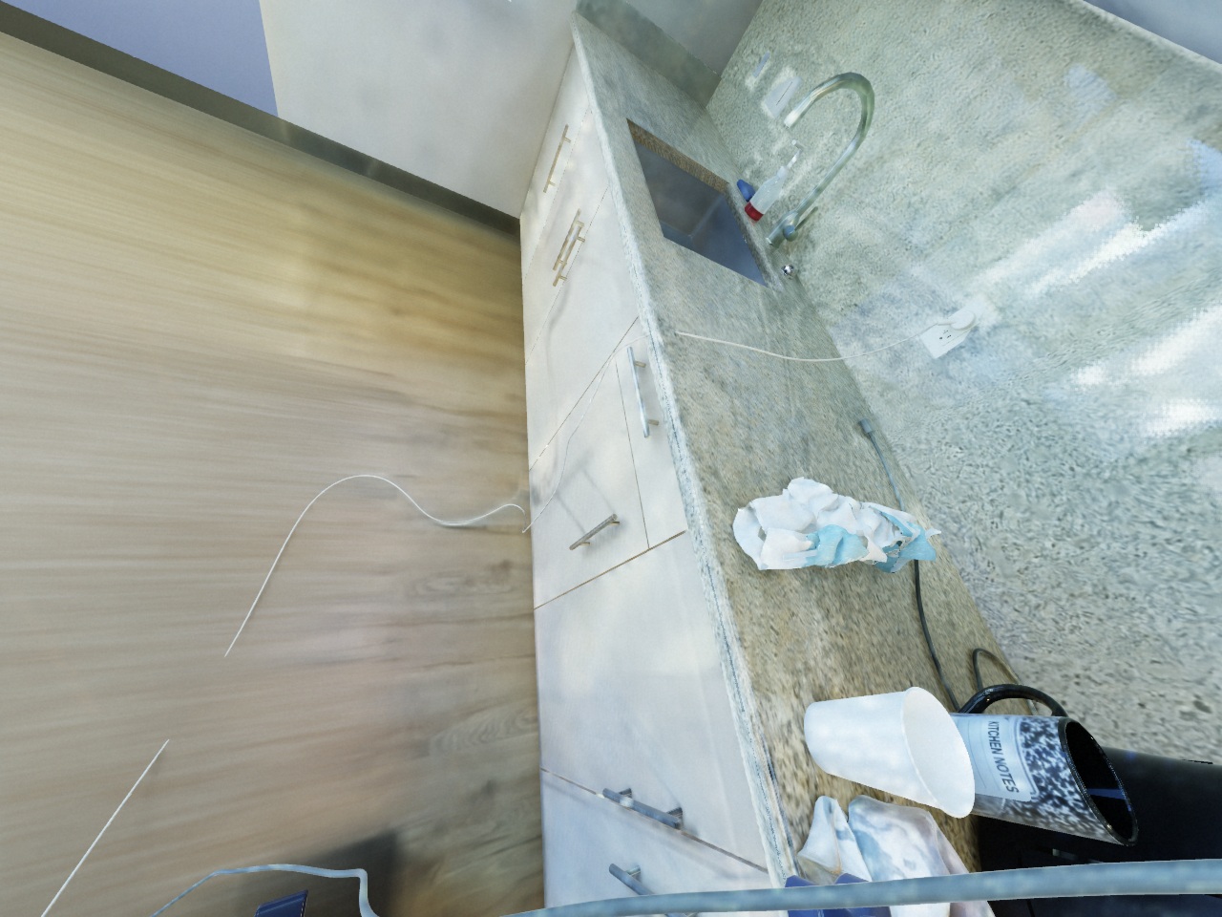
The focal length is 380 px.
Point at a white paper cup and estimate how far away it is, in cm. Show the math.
Pixel: (891, 759)
Edges: (879, 788), (914, 686)
Span in the image = √((914 − 879)² + (788 − 686)²) = 108 px
Actual span ≈ 9.3 cm
Depth = focal length × actual span ÷ span in the image = 380 × 9.3 ÷ 108 = 32.7 cm
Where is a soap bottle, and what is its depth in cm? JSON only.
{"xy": [753, 205], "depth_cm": 114.3}
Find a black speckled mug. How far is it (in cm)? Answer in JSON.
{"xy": [1068, 764], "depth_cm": 31.7}
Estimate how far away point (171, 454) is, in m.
0.929
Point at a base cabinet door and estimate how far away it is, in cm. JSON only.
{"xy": [592, 278], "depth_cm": 97.6}
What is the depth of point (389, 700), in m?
0.907
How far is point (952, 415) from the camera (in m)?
0.755
